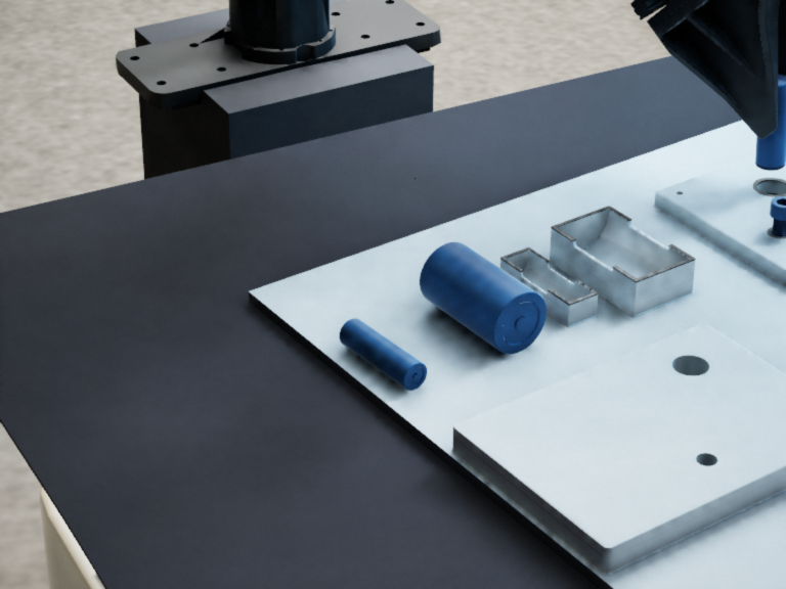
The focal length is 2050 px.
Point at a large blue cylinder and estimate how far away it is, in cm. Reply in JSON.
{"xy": [456, 292], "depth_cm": 97.4}
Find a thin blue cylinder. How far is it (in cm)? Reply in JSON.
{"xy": [381, 357], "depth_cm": 94.9}
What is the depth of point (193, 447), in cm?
91.7
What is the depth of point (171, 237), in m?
1.08
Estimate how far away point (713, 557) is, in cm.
84.2
